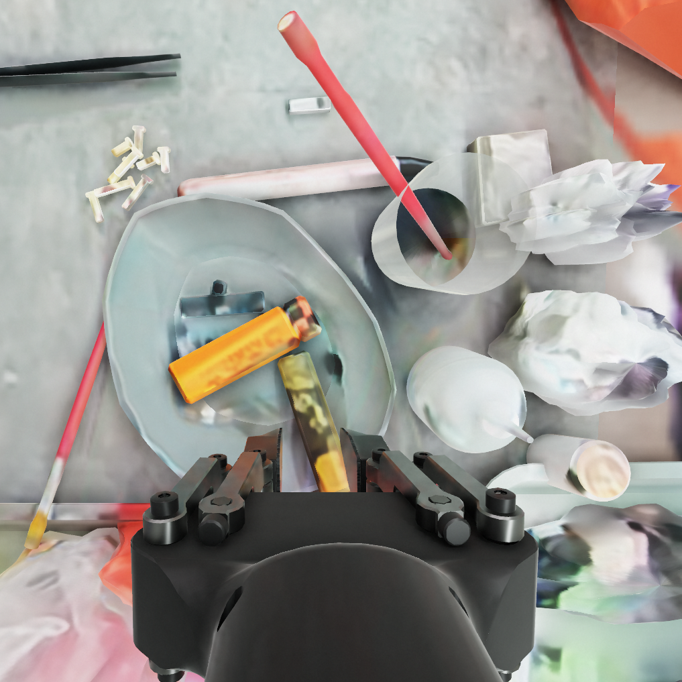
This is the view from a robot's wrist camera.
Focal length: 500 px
Prompt: Planning a pinch grasp: is the small cylindrical container seen at (564, 461) narrower than the 1.6 centimeters finger gap?
Response: nope

Prompt: Which object is bigger overall: the orange lighter seen at (238, 355) or the small cylindrical container seen at (564, 461)?
Response: bigger is the orange lighter

Prompt: Am I right that the squeeze bottle seen at (469, 387) is wider than 2.4 centimeters?
Response: yep

Prompt: Guess how far the clear cup seen at (425, 229) is from the lens.
Response: Close to 23.3 centimeters.

Prompt: How far from the camera would you say the small cylindrical container seen at (564, 461) is?
Response: I'd estimate 24.1 centimeters.

Prompt: Estimate how far from the lens the orange lighter seen at (238, 355) is.
Response: 26.2 centimeters or so.

